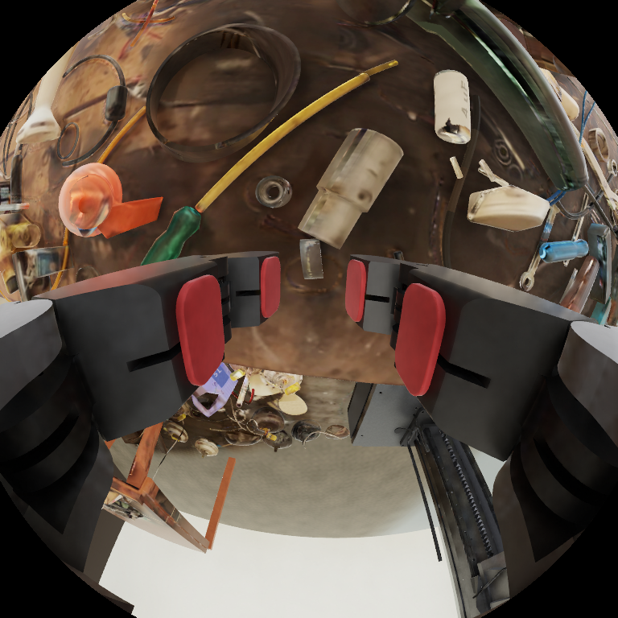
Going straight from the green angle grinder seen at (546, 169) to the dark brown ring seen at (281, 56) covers 25 cm.
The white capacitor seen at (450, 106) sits 11 cm from the camera.
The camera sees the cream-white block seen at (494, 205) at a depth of 13 cm.
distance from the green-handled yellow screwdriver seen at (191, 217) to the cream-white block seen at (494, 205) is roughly 22 cm
